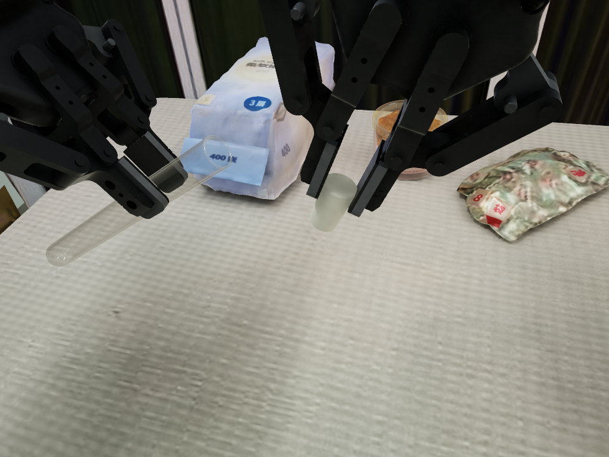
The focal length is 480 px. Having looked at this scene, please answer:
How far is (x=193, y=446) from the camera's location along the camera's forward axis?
0.330m

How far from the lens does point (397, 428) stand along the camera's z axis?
33.1 cm

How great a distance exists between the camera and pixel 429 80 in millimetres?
185

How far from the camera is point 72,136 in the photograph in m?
0.252

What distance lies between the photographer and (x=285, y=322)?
15.92 inches

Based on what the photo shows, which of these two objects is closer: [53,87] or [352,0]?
[352,0]

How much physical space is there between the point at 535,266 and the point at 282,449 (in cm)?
27.6

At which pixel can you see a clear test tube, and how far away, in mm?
(204, 159), 256 mm

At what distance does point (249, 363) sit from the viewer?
37.7 centimetres

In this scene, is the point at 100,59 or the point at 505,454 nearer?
the point at 100,59

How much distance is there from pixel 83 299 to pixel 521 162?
1.512 feet

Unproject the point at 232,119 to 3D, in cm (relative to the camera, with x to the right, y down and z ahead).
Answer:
(-7.7, -11.6, 50.8)

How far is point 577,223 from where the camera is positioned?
1.549 ft

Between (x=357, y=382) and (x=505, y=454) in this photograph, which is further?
(x=357, y=382)

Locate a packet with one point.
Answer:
(554, 190)

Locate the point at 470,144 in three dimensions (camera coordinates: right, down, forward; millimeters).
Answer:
(71, -36, 203)

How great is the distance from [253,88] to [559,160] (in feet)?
1.133

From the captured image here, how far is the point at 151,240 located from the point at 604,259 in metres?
0.437

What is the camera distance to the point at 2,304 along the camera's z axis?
1.447 feet
